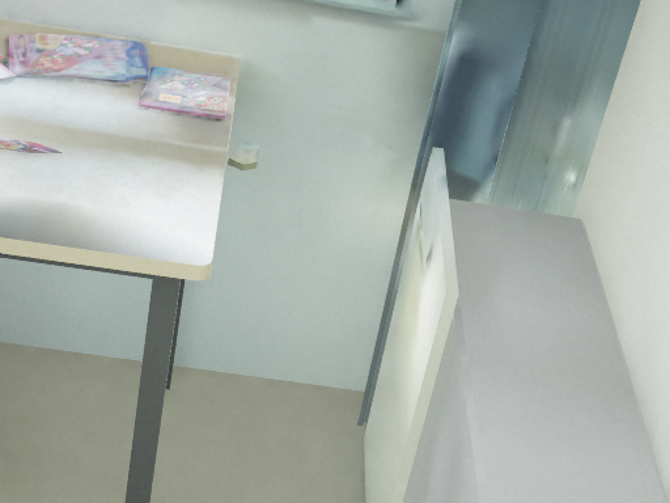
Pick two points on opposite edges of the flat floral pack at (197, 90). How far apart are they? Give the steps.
Actual size: about 14.1 cm
Opposite edges: (146, 84), (227, 94)
Size in pixels = sqrt((227 - 146)^2 + (94 - 84)^2) = 82 px
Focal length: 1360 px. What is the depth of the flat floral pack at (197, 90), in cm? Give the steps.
Depth = focal length * actual size / size in pixels = 1360 * 14.1 / 82 = 233.9 cm
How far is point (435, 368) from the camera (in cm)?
220.1
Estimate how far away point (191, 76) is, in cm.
240.6
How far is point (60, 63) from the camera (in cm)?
235.4
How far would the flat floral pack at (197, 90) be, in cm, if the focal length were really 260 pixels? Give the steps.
Depth = focal length * actual size / size in pixels = 260 * 14.1 / 82 = 44.7 cm
